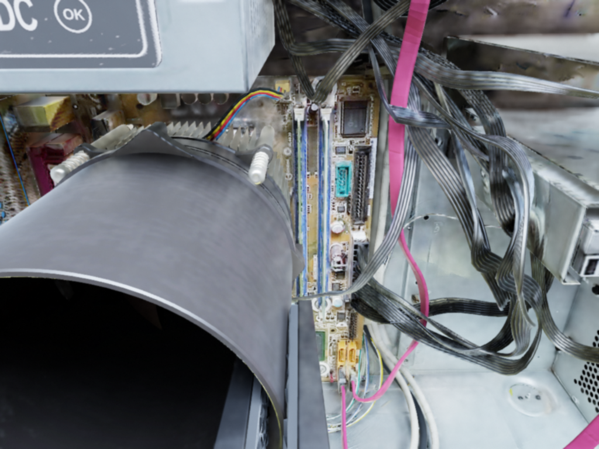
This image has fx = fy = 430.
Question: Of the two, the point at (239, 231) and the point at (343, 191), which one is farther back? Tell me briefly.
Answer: The point at (343, 191), by depth.

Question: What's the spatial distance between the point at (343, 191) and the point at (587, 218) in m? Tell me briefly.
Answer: Roughly 0.148 meters.

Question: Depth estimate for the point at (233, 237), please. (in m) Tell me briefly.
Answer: 0.118 meters or so.

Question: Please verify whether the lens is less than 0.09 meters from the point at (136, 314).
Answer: No

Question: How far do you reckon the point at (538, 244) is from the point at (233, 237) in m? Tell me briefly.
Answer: Straight line: 0.125 meters.

